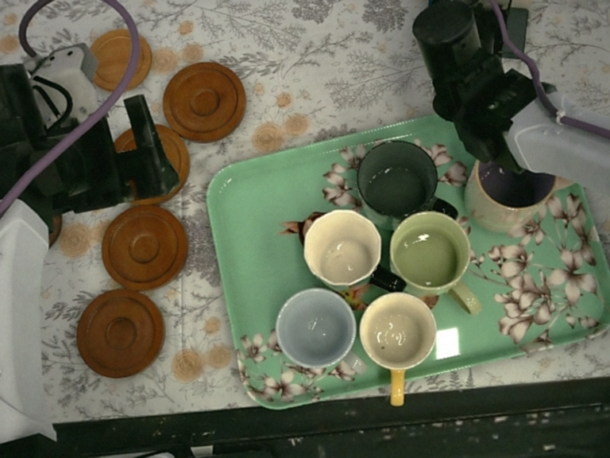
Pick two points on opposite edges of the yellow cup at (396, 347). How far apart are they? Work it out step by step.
True size ~ 7.5 cm
Edge pixels: (372, 360), (436, 328)
Apparent size = sqrt((436 - 372)**2 + (360 - 328)**2) = 72 px
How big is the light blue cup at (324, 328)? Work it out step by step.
True size ~ 8.7 cm
Edge pixels: (275, 322), (355, 333)
Apparent size = sqrt((355 - 275)**2 + (333 - 322)**2) = 81 px
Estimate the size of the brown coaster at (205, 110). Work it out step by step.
True size ~ 11.0 cm
Edge pixels: (166, 121), (242, 83)
Apparent size = sqrt((242 - 166)**2 + (121 - 83)**2) = 85 px
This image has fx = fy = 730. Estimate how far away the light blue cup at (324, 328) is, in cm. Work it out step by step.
Distance = focal length * true size / apparent size = 730 * 8.7 / 81 = 78.4 cm
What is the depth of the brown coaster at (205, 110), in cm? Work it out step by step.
Distance = focal length * true size / apparent size = 730 * 11.0 / 85 = 94.5 cm
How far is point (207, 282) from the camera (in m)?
0.915
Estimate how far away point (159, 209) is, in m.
0.928
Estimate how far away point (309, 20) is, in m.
0.979
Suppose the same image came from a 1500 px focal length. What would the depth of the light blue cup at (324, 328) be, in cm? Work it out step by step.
Distance = focal length * true size / apparent size = 1500 * 8.7 / 81 = 161.1 cm
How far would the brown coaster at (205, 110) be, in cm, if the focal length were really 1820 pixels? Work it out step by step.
Distance = focal length * true size / apparent size = 1820 * 11.0 / 85 = 235.5 cm
